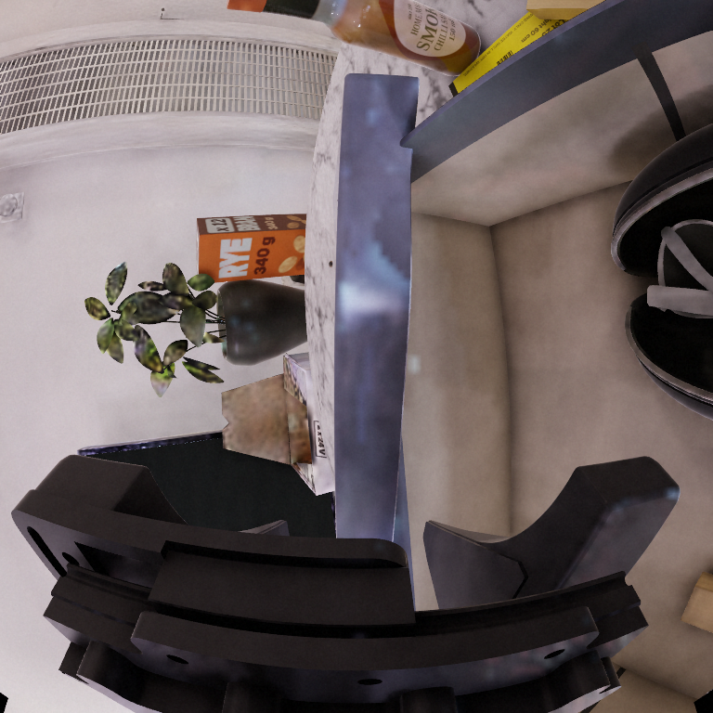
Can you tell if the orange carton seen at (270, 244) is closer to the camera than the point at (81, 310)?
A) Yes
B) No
A

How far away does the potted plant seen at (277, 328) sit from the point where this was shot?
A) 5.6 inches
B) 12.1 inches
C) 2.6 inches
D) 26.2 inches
D

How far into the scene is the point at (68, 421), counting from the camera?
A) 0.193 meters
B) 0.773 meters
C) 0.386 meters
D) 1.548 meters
B

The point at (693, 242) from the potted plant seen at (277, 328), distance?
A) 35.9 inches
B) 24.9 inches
B

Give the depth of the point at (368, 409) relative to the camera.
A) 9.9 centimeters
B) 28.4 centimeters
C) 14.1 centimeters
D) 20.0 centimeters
C

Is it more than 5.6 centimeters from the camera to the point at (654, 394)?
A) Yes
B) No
A

